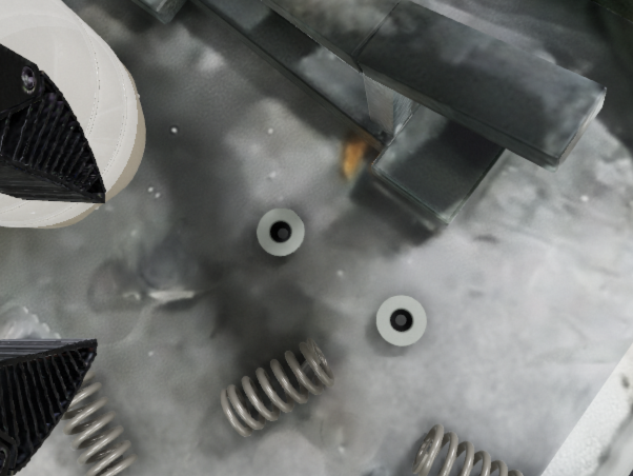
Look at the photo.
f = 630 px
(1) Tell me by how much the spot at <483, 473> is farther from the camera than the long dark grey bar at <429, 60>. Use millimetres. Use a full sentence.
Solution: The front-to-back separation from the long dark grey bar at <429, 60> back to the spot at <483, 473> is 80 millimeters.
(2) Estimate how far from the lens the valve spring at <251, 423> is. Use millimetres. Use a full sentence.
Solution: From where the picture was taken, the valve spring at <251, 423> is about 305 millimeters away.
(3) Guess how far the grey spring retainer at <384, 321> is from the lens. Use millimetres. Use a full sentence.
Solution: The grey spring retainer at <384, 321> appears at a camera distance of 318 millimeters.
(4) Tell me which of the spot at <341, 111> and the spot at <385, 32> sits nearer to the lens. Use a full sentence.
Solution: In this photo, of the spot at <341, 111> and the spot at <385, 32>, the one closer to the camera is the spot at <385, 32>.
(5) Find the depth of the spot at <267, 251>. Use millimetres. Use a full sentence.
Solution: In this image, the depth of the spot at <267, 251> is roughly 328 millimeters.
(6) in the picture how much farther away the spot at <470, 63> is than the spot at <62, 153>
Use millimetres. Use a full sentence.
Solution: How much farther the spot at <470, 63> is than the spot at <62, 153> from the camera: 40 millimeters.
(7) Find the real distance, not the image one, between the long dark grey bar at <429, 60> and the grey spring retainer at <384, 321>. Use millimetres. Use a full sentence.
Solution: The long dark grey bar at <429, 60> and the grey spring retainer at <384, 321> are 148 millimeters apart.
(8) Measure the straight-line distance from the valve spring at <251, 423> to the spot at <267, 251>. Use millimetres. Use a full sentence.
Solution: The straight-line distance between the valve spring at <251, 423> and the spot at <267, 251> is 85 millimeters.
